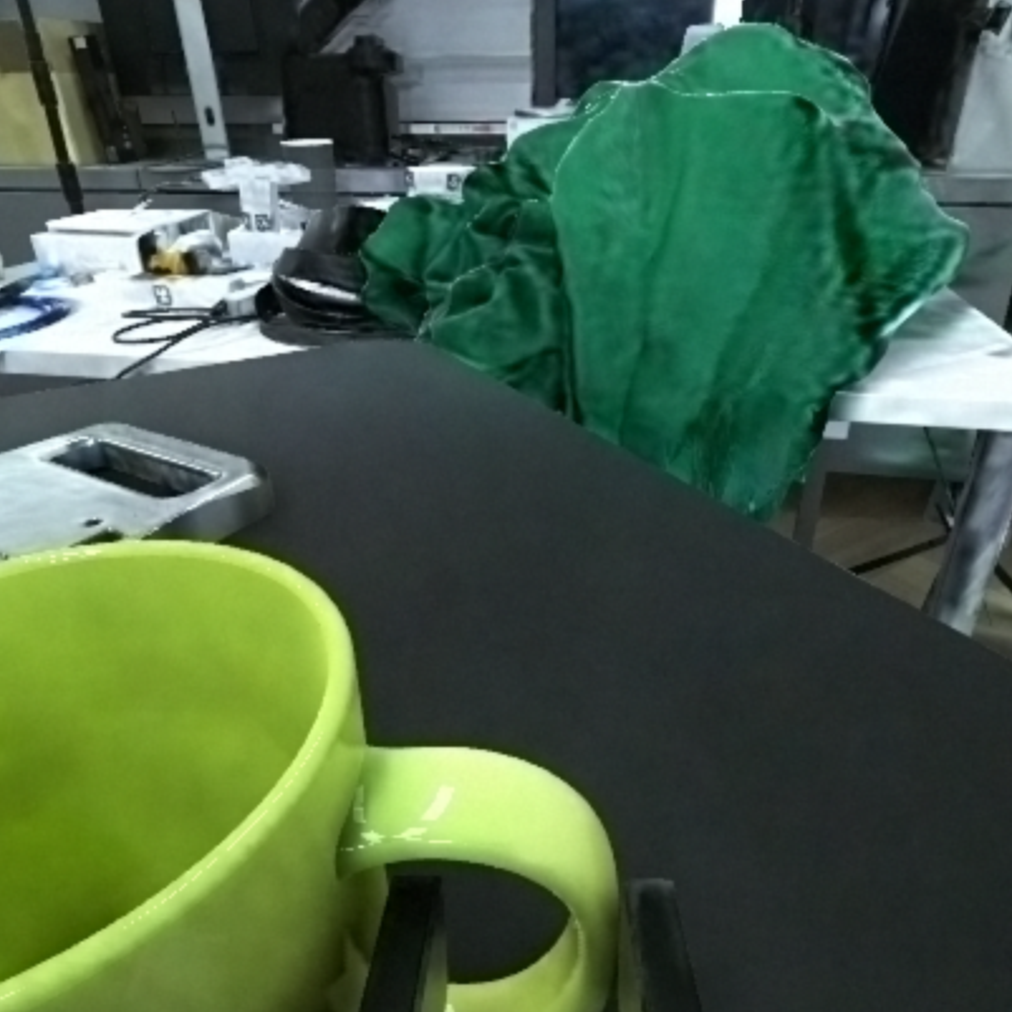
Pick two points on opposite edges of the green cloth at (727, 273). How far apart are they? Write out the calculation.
Real size ≈ 33.0 cm
Edges: (532, 128), (865, 376)
Size in the image = sqrt((865 - 532)^2 + (376 - 128)^2) = 415 px
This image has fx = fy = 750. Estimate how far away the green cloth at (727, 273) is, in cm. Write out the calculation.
Distance = focal length * real size / size in the image = 750 * 33.0 / 415 = 59.6 cm
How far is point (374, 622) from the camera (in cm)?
27.1
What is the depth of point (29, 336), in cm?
71.2
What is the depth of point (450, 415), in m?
0.453
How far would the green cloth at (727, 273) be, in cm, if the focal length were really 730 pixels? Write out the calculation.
Distance = focal length * real size / size in the image = 730 * 33.0 / 415 = 58.0 cm
